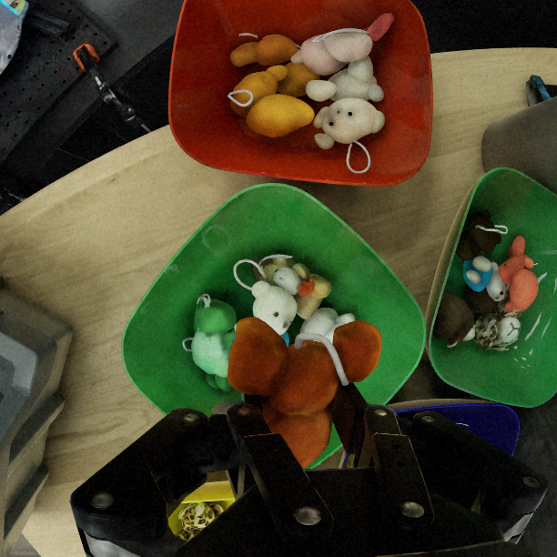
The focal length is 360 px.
Question: How far ahead of your fingertips is the toys at (360, 113), counting only the way the gripper faces?
(1) 21.0 inches
(2) 8.1 inches
(3) 5.0 inches
(4) 13.0 inches
Answer: (3) 5.0 inches

Question: What's the offset between my fingertips and the dark plush bear at (470, 238), per axis of my own frame?
(1) left by 7.4 inches, up by 3.0 inches, forward by 5.4 inches
(2) left by 7.4 inches, down by 3.0 inches, forward by 5.4 inches
(3) right by 7.4 inches, down by 3.0 inches, forward by 5.4 inches
(4) right by 7.4 inches, up by 3.0 inches, forward by 5.4 inches
Answer: (4) right by 7.4 inches, up by 3.0 inches, forward by 5.4 inches

Question: Is the toys at (360, 113) found on the right side of the jaws from the camera's view?
(1) No
(2) Yes
Answer: (2) Yes

Question: in gripper frame, up/down to the toys at (360, 113)?
(1) up by 6.9 inches
(2) down by 6.9 inches
Answer: (1) up by 6.9 inches

